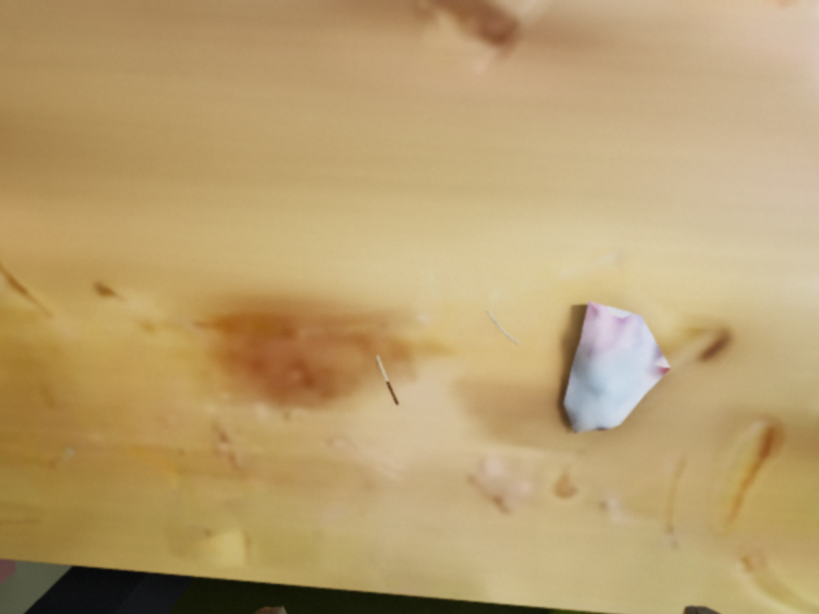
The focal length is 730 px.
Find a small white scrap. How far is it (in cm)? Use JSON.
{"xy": [602, 376], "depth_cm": 23.4}
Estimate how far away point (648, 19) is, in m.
0.216
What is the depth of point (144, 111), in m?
0.231
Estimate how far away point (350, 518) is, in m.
0.264
